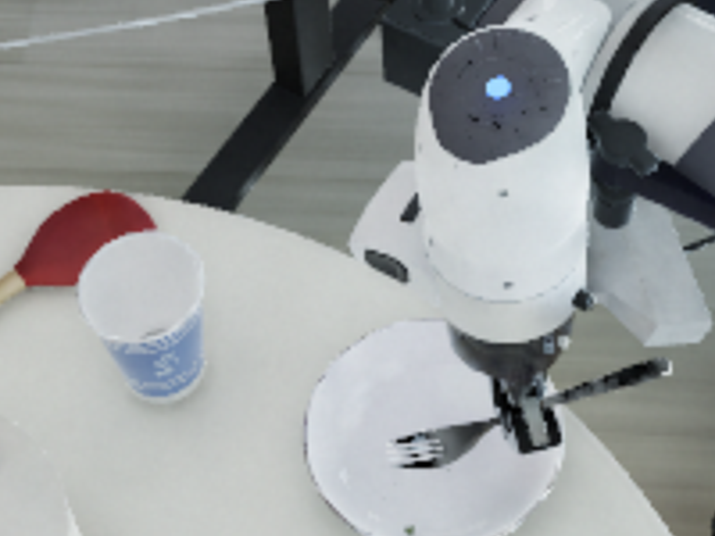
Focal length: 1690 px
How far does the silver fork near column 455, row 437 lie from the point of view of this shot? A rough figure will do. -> 112 centimetres
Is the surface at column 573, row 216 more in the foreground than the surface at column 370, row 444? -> yes
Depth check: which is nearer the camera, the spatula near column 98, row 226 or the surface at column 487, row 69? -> the surface at column 487, row 69
